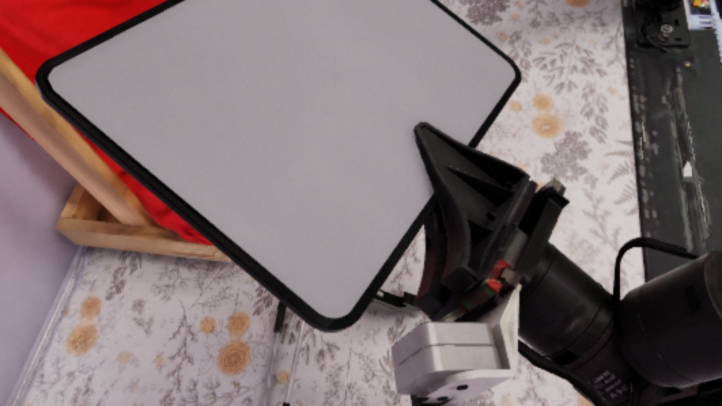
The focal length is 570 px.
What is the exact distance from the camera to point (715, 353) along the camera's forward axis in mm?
279

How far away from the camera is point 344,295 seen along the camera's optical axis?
0.300m

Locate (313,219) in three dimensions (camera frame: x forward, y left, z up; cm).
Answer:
(31.6, 2.6, -0.9)

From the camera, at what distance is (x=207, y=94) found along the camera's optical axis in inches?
12.96

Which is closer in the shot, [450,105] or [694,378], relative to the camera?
[694,378]

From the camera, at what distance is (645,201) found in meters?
0.715

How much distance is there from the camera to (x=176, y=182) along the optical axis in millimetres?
293

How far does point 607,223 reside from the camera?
0.710 m

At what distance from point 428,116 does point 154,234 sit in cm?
46.2

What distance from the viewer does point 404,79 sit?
1.336ft

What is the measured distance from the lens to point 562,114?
79.6 cm

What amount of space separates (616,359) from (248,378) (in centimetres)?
45.7

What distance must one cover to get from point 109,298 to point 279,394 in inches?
10.51

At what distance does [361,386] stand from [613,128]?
47.6cm

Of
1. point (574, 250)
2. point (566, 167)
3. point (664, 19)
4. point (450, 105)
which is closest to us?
point (450, 105)

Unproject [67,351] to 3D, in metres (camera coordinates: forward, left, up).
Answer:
(0.722, 0.365, -0.183)

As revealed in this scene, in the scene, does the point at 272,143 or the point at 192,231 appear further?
the point at 192,231

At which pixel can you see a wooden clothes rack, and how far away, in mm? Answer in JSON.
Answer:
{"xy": [95, 215], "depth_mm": 805}
